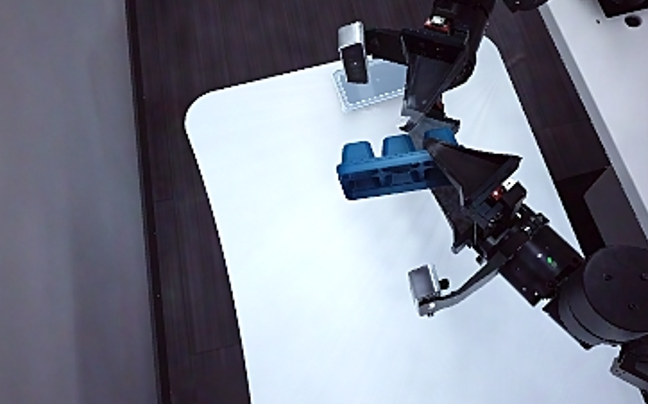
Any idea how far the spot at pixel (562, 147) is from the dark blue ice cube tray at (398, 152) in meters? A rough figure will do.
1.08
Any idea how far the spot at pixel (562, 77) is from the spot at pixel (221, 267) in meters? A rough figure will do.
1.03
Any idea how far the spot at pixel (596, 265) is from the spot at pixel (643, 77) in meters? A rough figure will do.
0.40
Any idea how far the spot at pixel (378, 172) is from the spot at pixel (45, 176) in meters? A rough figure will do.
0.66
What depth does the camera see the spot at pixel (45, 176) at in meters? A rough figure will do.
0.93
